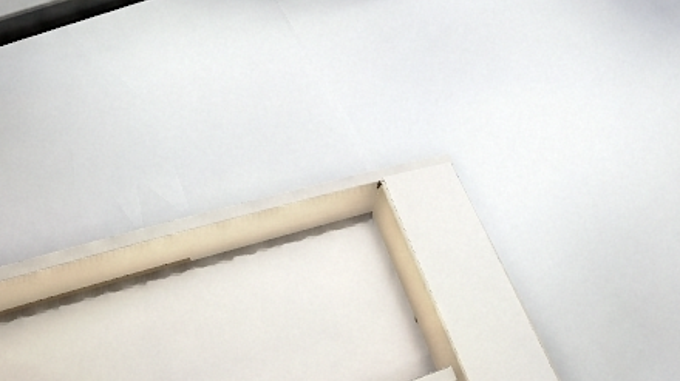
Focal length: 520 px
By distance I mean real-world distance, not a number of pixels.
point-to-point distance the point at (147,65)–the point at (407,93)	135 millimeters
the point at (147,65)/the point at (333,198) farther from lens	the point at (147,65)
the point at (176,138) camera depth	258 millimeters
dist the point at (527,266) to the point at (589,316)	34 millimeters
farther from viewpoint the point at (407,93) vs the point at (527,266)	the point at (407,93)
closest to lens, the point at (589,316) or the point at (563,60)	the point at (589,316)
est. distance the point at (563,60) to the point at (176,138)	215 millimeters
